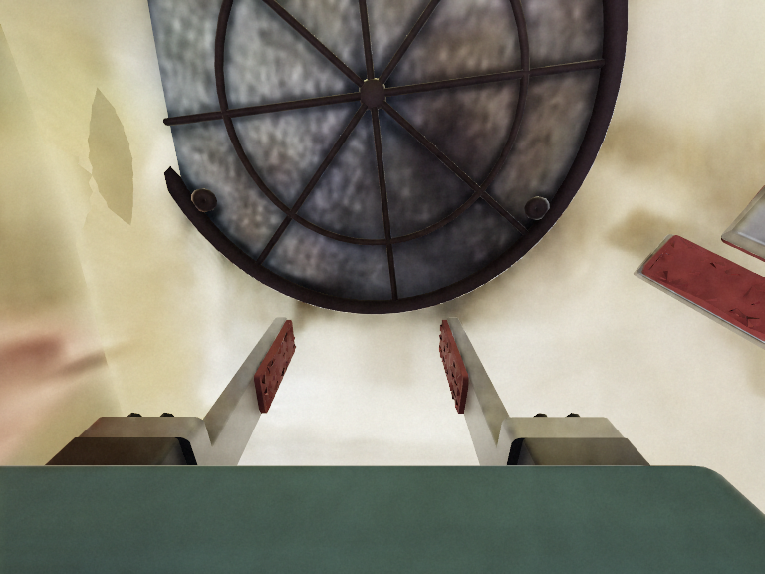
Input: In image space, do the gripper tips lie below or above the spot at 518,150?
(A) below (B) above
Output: A
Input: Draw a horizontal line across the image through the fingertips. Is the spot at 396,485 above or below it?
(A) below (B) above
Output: A
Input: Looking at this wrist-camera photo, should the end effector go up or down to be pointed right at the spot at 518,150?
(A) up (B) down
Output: A
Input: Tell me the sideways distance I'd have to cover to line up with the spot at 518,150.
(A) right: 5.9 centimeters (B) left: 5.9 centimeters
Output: A
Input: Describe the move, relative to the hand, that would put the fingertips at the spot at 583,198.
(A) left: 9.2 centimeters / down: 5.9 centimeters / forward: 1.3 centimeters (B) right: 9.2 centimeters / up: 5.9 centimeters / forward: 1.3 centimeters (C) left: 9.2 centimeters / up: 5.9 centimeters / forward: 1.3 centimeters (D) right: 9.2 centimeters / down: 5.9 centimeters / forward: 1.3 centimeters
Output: B
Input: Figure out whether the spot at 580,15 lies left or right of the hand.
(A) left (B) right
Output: B
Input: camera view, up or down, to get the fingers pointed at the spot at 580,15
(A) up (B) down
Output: A
